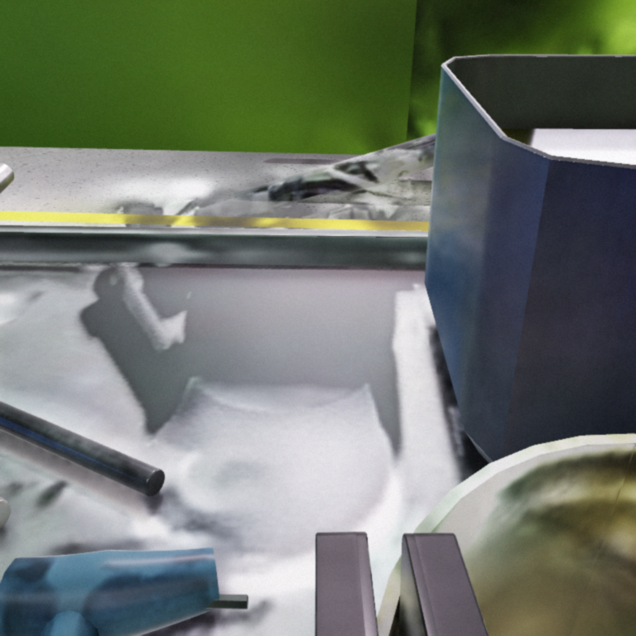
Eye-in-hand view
Do I correct left or right to get aligned with the long dark rod at x=74, y=448?
a. right
b. left
b. left
How far should I advance the hand so its fingertips are level with the long dark rod at x=74, y=448?
a. 0.135m
b. 0.277m
a. 0.135m
